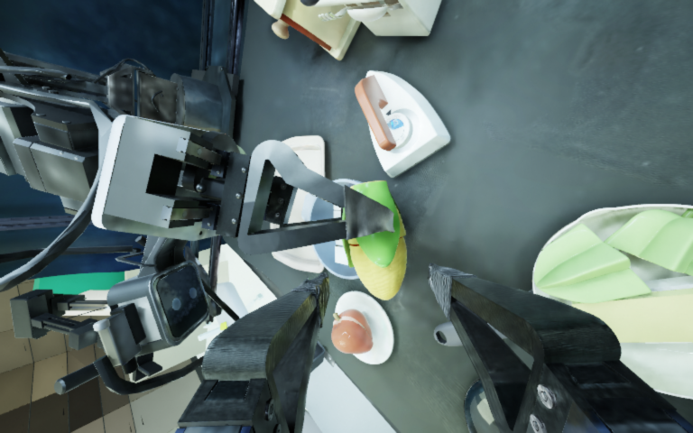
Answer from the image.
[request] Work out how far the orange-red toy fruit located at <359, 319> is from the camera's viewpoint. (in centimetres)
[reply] About 29.9 cm.
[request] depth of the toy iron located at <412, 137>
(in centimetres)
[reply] Depth: 24.0 cm.
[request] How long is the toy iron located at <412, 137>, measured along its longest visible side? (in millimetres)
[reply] 123 mm.
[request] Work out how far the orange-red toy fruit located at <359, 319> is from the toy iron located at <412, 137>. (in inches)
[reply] Looks like 9.0 in.
